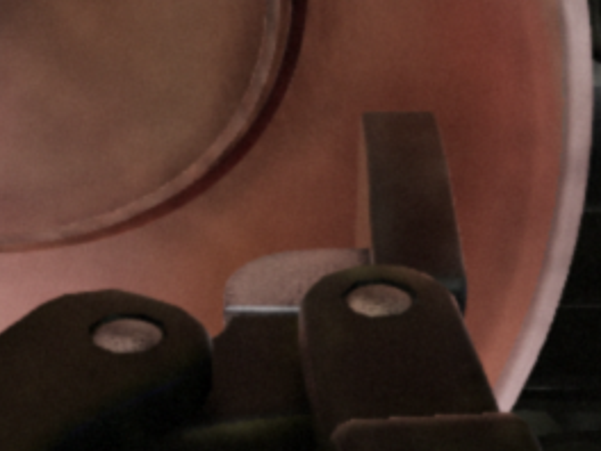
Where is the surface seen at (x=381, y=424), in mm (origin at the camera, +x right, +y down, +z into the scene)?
(5, 12, 100)

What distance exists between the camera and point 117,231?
7.63 inches

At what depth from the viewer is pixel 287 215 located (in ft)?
0.612

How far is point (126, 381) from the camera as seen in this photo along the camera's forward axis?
0.111 meters

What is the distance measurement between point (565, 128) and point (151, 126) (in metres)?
0.056

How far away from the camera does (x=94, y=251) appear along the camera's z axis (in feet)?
0.647

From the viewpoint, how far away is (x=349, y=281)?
0.124 meters

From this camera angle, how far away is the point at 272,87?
17.7 cm

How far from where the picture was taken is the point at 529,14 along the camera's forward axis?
0.502 feet

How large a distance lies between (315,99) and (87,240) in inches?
1.35

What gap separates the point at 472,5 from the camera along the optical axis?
0.159m

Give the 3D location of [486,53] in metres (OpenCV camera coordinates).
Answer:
(0.018, -0.017, 0.161)

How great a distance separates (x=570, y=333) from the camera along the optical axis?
0.363 metres

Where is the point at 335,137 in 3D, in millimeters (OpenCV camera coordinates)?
(4, -9, 180)
